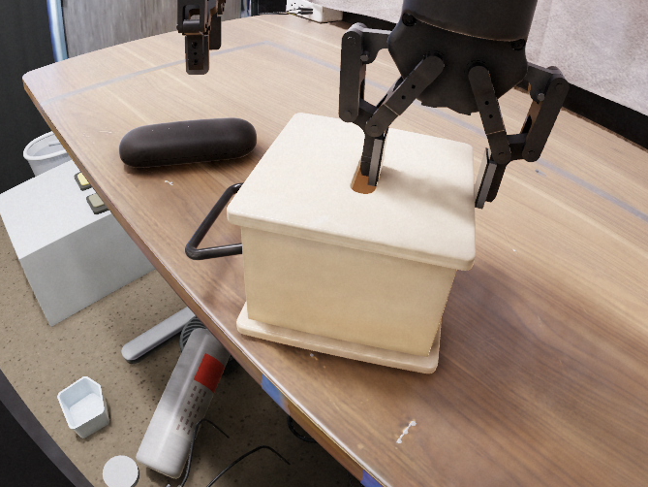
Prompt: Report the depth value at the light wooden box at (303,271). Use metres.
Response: 0.307

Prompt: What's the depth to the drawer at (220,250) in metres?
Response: 0.345

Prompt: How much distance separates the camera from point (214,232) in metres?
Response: 0.446

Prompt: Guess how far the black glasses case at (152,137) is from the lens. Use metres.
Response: 0.512

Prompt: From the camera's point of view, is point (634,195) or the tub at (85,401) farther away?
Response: tub at (85,401)

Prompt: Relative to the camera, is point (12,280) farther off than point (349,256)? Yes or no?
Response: yes

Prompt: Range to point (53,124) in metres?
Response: 0.622

